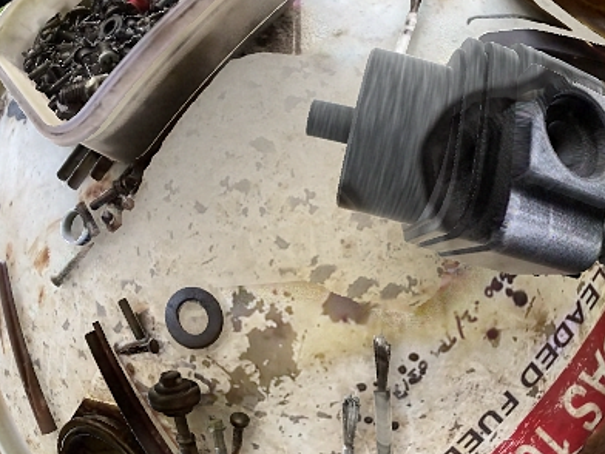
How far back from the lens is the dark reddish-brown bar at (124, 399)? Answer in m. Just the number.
0.146
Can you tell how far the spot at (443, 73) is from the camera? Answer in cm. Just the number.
8.4
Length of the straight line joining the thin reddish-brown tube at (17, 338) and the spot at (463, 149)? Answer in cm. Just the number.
23.9
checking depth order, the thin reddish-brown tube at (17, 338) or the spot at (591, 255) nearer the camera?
spot at (591, 255)
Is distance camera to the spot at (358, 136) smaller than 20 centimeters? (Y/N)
Y
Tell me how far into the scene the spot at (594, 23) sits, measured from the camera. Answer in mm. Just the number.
136
